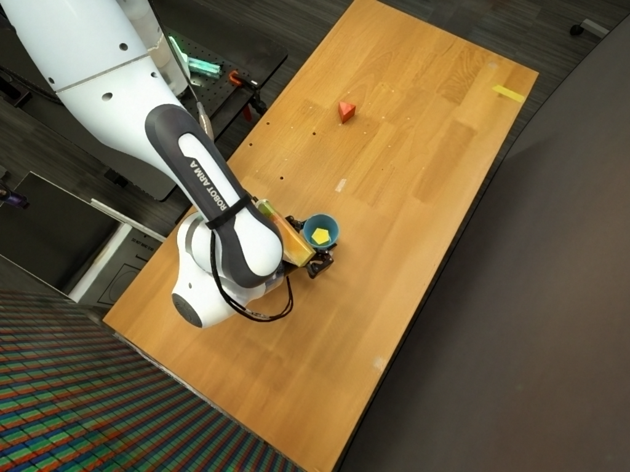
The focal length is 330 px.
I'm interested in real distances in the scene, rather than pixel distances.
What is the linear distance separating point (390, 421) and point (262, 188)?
0.833m

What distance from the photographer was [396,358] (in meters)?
1.395

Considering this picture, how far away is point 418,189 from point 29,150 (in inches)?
78.74

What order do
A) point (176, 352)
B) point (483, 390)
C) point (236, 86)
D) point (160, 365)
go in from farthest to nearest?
point (160, 365)
point (236, 86)
point (176, 352)
point (483, 390)

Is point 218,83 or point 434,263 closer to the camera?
point 434,263

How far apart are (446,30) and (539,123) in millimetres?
908

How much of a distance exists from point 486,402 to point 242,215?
61.3cm

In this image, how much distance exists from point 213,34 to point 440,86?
0.705 m

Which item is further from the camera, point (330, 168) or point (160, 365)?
point (160, 365)

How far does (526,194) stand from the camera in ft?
3.647

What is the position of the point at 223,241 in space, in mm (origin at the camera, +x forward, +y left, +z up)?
(424, 117, -7)

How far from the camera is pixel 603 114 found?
0.924m

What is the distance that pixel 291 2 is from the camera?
6.689ft

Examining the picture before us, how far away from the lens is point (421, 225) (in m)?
0.831

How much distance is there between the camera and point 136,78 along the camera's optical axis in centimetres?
35.9

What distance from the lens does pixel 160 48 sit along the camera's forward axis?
786 millimetres

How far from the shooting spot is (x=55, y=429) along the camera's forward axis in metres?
0.688

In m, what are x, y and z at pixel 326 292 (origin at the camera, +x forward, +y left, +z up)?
(0.783, -0.027, -0.134)

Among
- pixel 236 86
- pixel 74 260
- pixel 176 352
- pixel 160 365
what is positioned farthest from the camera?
pixel 160 365

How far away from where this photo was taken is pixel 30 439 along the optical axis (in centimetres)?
63.2

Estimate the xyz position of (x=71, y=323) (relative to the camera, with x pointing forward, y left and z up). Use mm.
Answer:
(1187, 868, -313)

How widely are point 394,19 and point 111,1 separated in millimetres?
932

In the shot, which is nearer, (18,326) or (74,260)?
(18,326)
